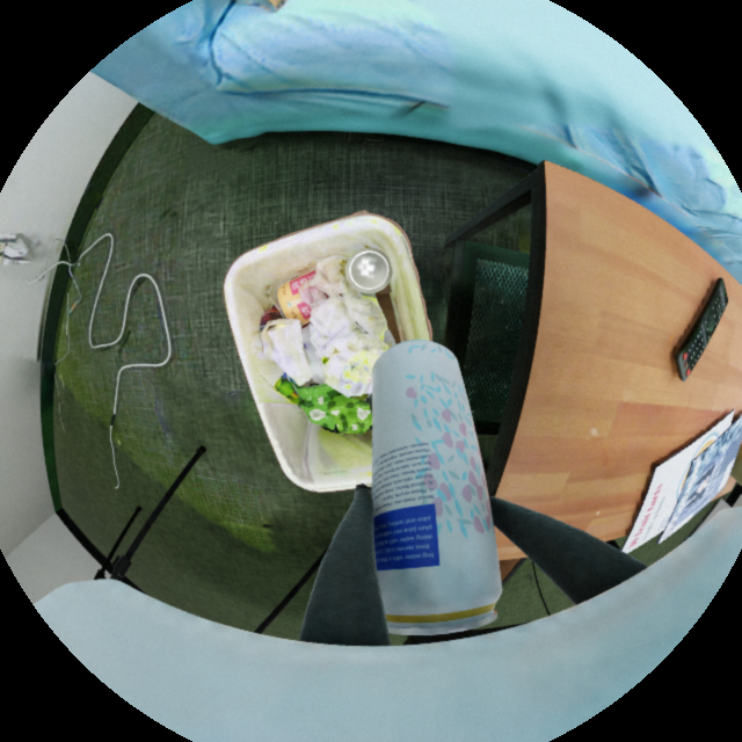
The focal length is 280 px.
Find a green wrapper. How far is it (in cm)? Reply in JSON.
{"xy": [320, 399], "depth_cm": 41.9}
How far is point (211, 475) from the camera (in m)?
0.86
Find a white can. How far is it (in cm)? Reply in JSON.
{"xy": [434, 574], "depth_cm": 8.0}
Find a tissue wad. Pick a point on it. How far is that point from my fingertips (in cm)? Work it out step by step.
Where the fingertips would meet: at (428, 509), depth: about 12.9 cm
Tissue wad: at (278, 332), depth: about 34.2 cm
Forward = object depth - fingertip depth = 34.2 - 12.9 = 21.3 cm
Right of the fingertips: about -14.5 cm
Down from the fingertips: about -11.9 cm
Total distance = sqrt(forward^2 + right^2 + down^2) = sqrt(21.3^2 + (-14.5)^2 + (-11.9)^2) = 28.4 cm
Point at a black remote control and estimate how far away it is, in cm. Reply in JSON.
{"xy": [689, 348], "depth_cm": 17.9}
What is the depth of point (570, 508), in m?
0.27
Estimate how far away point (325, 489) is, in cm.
36.8
